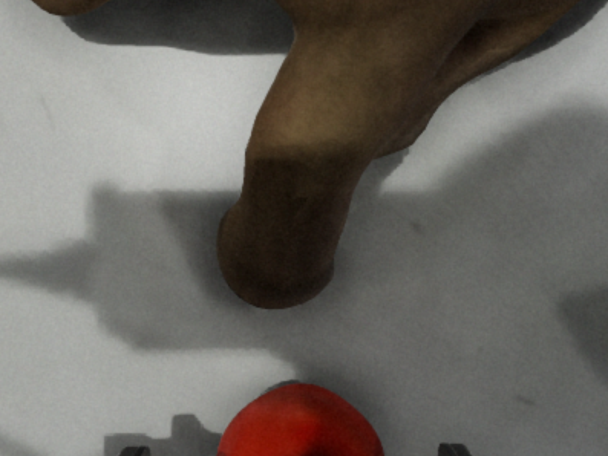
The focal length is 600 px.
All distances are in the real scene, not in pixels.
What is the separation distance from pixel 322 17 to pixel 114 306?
11.2cm

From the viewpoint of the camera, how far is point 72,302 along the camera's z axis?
0.574 feet

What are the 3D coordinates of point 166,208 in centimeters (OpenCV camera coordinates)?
(-4.0, -0.5, 17.3)

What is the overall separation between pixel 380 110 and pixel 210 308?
0.09 metres

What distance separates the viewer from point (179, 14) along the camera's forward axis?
0.17 metres

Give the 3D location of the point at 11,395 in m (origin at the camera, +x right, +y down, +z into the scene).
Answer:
(-0.088, 0.051, 0.177)

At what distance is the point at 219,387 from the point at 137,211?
0.06 meters

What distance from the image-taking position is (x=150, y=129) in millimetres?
171

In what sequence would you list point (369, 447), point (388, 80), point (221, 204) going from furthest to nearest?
1. point (221, 204)
2. point (369, 447)
3. point (388, 80)

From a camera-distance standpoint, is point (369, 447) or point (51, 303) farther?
point (51, 303)

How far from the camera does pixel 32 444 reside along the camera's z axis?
178 mm

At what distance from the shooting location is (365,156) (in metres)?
0.12

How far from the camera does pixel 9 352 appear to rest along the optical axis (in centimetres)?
17.6

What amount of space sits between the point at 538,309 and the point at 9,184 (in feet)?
0.52

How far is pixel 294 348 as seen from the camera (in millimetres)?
177

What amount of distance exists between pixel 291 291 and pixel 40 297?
78mm

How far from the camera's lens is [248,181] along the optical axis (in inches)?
4.97

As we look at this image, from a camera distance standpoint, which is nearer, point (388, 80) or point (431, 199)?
point (388, 80)

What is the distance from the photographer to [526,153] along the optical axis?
0.17 meters

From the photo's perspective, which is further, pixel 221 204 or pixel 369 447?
pixel 221 204

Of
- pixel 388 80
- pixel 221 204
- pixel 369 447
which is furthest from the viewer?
pixel 221 204

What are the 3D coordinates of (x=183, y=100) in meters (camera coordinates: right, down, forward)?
(-0.034, -0.036, 0.171)

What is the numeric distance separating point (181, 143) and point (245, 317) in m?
0.05
